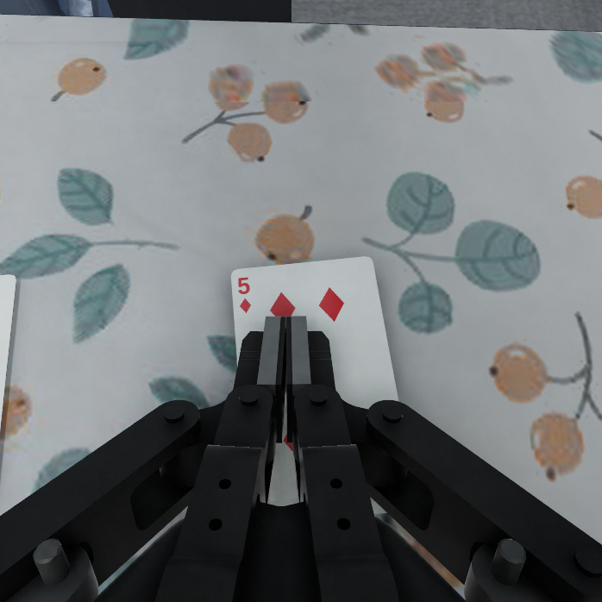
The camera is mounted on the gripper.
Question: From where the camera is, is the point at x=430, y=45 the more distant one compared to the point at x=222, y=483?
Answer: Yes.

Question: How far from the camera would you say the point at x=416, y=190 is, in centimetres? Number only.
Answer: 22.0

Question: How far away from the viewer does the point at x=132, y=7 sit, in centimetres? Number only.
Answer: 38.2

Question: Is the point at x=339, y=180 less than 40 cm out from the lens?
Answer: Yes.

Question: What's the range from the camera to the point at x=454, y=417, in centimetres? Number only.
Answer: 18.5

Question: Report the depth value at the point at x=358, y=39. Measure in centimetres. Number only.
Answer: 25.2

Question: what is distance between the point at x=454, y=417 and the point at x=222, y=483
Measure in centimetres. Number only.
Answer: 11.1

